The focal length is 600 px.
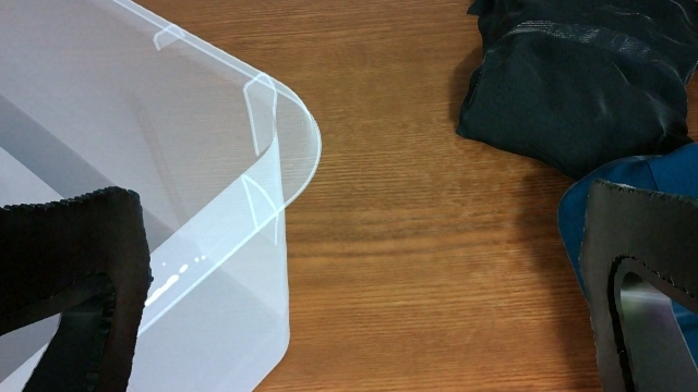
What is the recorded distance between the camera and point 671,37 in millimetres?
347

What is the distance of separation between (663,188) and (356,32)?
9.09 inches

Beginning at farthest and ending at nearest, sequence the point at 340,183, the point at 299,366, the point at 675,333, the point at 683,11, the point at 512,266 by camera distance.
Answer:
the point at 683,11
the point at 340,183
the point at 512,266
the point at 299,366
the point at 675,333

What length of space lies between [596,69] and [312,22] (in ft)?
0.623

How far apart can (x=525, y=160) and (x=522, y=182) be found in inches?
0.62

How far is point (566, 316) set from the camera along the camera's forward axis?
276 mm

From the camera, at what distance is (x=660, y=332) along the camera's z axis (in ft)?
0.227

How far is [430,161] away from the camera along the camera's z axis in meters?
0.335

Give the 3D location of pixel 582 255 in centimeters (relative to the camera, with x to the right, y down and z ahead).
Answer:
(3.4, 0.9, 8.6)

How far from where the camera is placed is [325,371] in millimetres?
265

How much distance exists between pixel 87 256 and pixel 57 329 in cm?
1.3

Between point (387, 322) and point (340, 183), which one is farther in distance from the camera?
point (340, 183)

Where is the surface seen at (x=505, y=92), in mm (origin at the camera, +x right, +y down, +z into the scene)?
(85, -57, 325)

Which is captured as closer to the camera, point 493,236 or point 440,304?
point 440,304

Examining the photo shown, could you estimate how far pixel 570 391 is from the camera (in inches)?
10.04

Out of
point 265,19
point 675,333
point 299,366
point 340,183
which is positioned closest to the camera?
point 675,333

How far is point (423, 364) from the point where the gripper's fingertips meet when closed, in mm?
196

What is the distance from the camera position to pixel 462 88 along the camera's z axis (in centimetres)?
36.9

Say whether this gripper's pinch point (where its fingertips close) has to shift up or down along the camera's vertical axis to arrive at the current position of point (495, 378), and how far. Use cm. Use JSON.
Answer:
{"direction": "down", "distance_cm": 7.4}

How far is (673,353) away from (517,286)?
0.735ft

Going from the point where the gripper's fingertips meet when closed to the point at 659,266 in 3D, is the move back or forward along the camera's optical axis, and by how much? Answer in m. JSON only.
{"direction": "back", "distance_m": 0.024}

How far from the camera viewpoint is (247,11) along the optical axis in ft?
1.399

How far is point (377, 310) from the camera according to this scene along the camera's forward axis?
28.1 centimetres

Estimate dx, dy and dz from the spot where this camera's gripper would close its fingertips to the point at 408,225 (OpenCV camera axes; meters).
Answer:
(0.030, 0.010, 0.225)

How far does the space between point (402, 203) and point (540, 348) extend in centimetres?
10.0

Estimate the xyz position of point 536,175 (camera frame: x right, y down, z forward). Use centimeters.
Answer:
(10.2, -1.1, 32.6)

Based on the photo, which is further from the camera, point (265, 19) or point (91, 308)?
point (265, 19)
